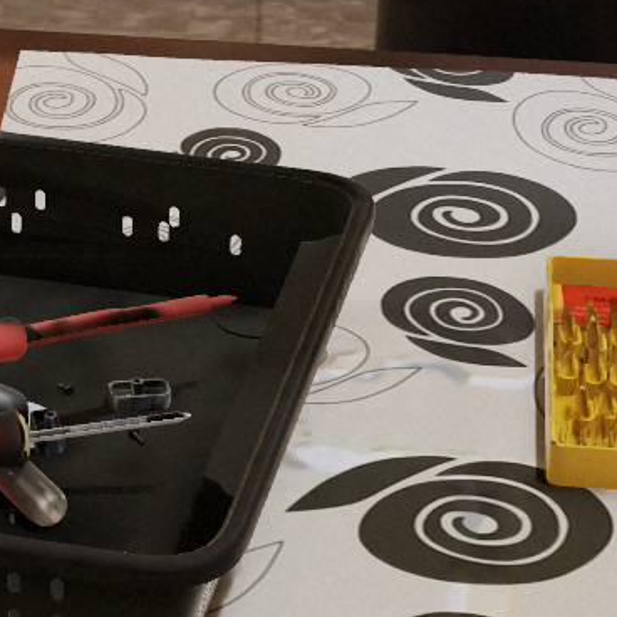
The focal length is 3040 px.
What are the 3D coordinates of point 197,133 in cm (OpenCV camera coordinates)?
(-4.2, -6.6, 114.6)

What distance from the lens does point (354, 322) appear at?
1.023m

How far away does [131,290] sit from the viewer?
3.357 feet

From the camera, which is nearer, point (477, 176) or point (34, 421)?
point (34, 421)

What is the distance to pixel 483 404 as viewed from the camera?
3.212 feet

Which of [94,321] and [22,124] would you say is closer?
[94,321]

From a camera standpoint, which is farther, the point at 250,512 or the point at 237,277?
the point at 237,277

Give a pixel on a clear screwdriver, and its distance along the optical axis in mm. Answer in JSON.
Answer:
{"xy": [39, 502], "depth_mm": 887}

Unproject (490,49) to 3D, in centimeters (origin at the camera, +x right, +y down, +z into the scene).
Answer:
(8.1, -11.5, 135.1)

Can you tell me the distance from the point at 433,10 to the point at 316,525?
0.491m

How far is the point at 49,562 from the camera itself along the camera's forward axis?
0.793 meters

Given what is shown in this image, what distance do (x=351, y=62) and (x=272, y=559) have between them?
14.26 inches

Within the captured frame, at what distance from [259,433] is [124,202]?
6.94 inches

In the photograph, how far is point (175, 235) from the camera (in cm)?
101.0

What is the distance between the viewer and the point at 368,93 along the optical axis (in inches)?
46.70

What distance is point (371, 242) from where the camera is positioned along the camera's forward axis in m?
1.075

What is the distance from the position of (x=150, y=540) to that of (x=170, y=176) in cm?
15.8

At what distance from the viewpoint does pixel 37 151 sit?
1007 millimetres
